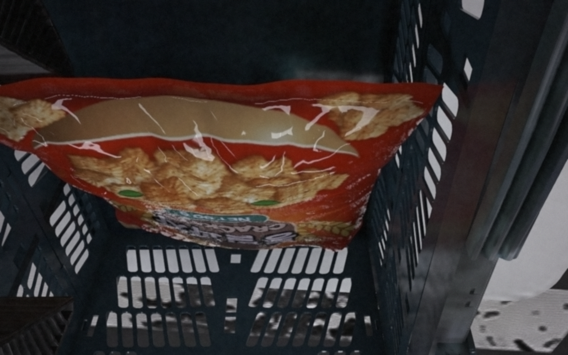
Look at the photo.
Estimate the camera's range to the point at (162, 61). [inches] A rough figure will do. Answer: Around 11 inches
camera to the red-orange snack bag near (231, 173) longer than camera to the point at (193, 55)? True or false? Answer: False
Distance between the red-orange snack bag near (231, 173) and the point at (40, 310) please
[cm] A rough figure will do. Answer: Around 8 centimeters
